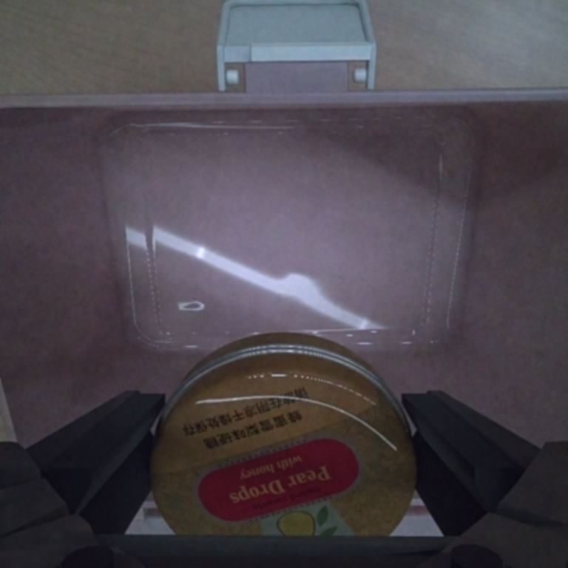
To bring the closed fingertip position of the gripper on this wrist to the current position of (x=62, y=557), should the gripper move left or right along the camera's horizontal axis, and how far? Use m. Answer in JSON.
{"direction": "left", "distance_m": 0.024}

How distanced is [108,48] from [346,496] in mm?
243

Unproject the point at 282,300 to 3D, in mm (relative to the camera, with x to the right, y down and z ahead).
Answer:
(-1, 10, 295)

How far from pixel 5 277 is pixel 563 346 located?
0.213 m

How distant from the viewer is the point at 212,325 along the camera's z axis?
0.988 ft

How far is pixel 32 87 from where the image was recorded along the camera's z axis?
25.4 centimetres

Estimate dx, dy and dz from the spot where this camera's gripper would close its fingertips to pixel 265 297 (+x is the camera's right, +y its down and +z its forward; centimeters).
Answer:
(-1.1, -3.4, 14.6)

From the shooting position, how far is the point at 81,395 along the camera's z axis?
234mm

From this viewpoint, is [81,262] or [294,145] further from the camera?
[294,145]

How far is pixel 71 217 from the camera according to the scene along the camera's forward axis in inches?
8.89

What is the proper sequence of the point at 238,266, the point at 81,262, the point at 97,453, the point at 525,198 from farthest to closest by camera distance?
the point at 238,266 > the point at 81,262 > the point at 525,198 > the point at 97,453

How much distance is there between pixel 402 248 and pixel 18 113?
0.206 m

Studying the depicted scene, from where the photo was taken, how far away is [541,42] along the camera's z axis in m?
0.247

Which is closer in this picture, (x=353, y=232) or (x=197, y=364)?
(x=197, y=364)

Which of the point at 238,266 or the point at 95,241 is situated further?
the point at 238,266

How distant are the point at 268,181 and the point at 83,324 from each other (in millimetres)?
125

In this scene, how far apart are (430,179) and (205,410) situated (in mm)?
207

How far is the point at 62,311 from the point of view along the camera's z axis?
21.7 centimetres

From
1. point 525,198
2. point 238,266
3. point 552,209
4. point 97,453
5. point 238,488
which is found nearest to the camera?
point 97,453

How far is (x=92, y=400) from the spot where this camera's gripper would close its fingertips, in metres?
0.134

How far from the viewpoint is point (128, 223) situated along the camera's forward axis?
0.277 m

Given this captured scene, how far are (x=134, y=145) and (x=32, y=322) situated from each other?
0.117m

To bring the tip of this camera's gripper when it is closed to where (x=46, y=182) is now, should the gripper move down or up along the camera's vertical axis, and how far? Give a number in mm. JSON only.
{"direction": "up", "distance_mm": 86}

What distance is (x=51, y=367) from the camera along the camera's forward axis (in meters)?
0.207

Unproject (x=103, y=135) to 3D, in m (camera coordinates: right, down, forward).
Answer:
(-0.098, -0.080, 0.256)

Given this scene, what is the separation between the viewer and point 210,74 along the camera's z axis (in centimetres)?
25.2

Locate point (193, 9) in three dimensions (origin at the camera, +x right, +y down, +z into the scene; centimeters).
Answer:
(-4.6, -14.0, 24.1)
